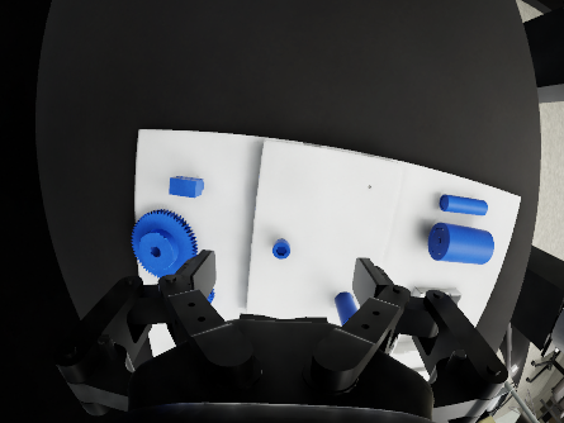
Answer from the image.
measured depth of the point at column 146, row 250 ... 0.189 m.
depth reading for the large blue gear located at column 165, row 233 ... 0.191 m.
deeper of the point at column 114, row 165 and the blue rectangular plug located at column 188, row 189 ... The point at column 114, row 165.
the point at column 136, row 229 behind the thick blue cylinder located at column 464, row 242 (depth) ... 0.028 m.
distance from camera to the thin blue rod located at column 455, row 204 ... 0.179 m.
